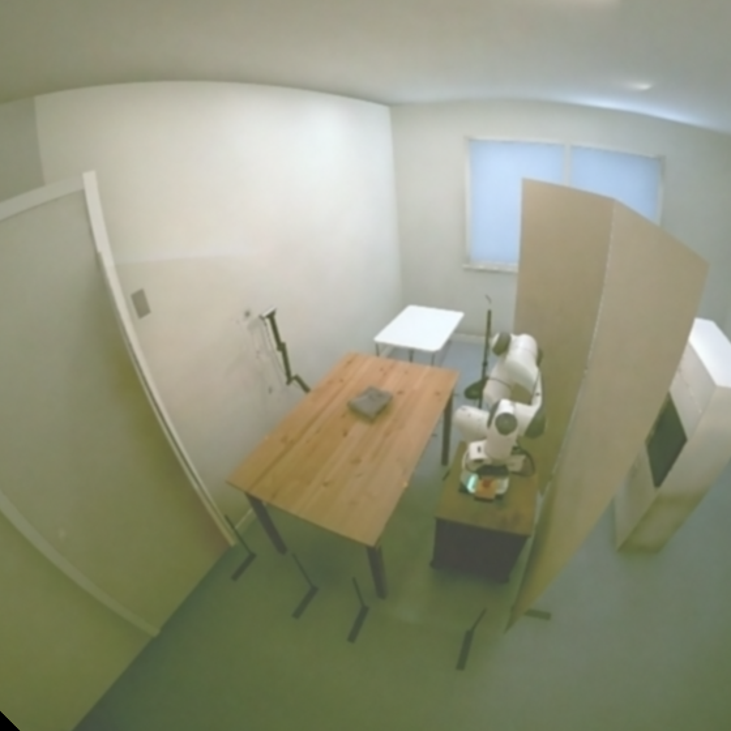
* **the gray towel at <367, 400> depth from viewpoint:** 6.1 ft
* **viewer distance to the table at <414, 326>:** 8.3 ft
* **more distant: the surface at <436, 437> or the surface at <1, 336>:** The surface at <436, 437>
